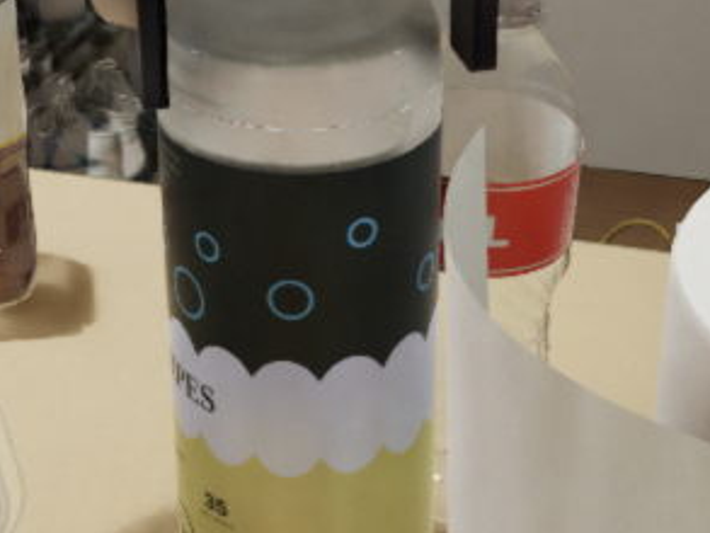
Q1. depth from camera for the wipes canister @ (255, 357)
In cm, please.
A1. That's 60.7cm.

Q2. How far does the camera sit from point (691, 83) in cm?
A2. 249.6cm, roughly.

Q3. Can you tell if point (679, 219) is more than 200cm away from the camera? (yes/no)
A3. yes

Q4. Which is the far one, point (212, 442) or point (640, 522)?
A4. Point (212, 442) is farther.

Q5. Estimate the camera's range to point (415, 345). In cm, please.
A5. About 62.4cm.

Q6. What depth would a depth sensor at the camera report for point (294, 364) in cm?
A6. It's 60.6cm away.

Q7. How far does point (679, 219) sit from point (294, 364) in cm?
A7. That's roughly 192.4cm.

